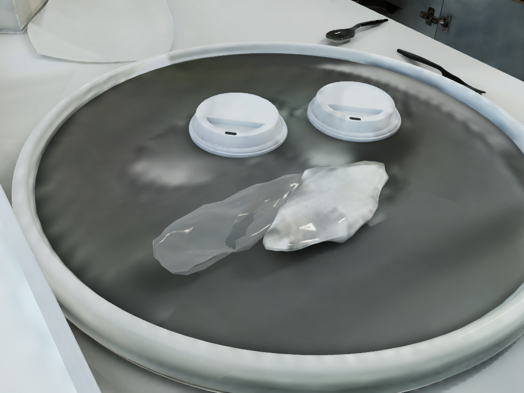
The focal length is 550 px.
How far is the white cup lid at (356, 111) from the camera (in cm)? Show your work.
True size ≈ 8.9 cm
Opposite edges: (308, 105), (400, 118)
Size in pixels = √((400 − 308)² + (118 − 105)²) = 93 px
Depth = focal length × true size ÷ size in pixels = 550 × 8.9 ÷ 93 = 52.6 cm
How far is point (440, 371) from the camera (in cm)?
32.6
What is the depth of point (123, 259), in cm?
37.9
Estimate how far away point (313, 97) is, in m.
0.55
